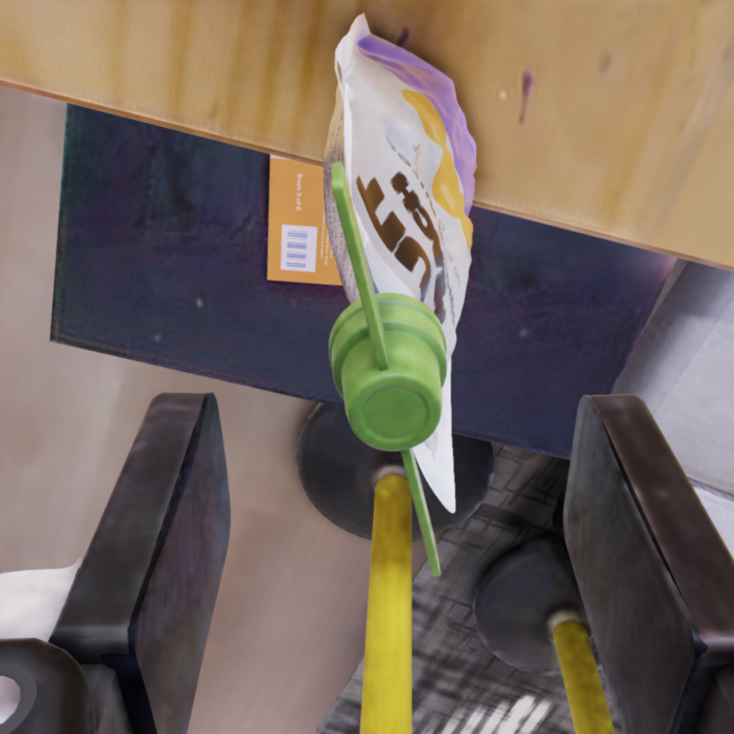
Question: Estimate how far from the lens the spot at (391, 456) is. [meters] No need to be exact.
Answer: 1.34 m

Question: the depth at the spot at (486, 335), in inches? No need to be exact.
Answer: 33 in

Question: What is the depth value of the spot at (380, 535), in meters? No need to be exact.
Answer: 1.22 m

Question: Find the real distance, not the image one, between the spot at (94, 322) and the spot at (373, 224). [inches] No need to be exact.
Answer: 30 in

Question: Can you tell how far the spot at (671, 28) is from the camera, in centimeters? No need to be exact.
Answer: 20 cm

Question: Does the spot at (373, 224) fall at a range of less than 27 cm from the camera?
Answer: Yes

